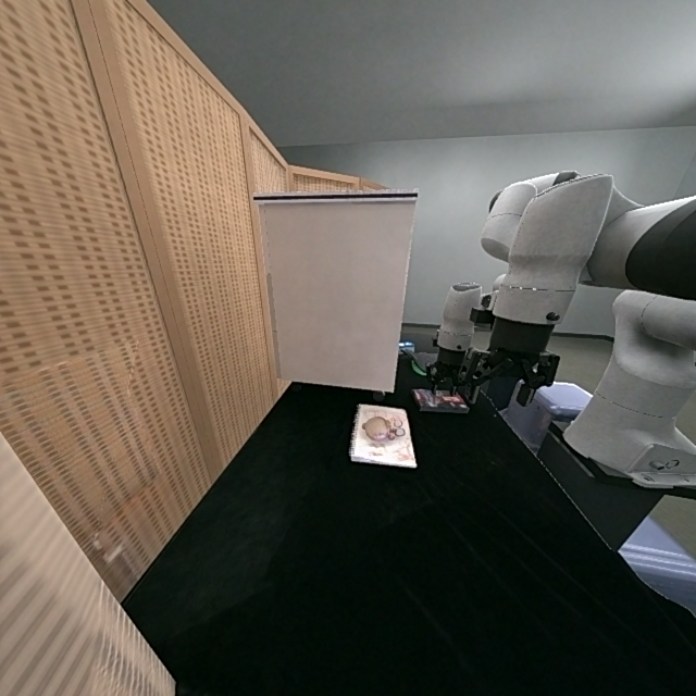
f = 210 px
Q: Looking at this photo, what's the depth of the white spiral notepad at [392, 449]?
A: 507 millimeters
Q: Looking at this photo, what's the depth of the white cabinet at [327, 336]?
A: 634 millimeters
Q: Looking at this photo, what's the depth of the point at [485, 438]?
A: 560 millimeters
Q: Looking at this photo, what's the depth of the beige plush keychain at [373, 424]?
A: 531 millimeters
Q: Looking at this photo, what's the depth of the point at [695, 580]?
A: 564 millimeters
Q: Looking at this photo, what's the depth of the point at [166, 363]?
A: 589 millimeters
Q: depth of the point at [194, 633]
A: 255 millimeters
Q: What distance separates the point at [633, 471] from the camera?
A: 444 millimeters
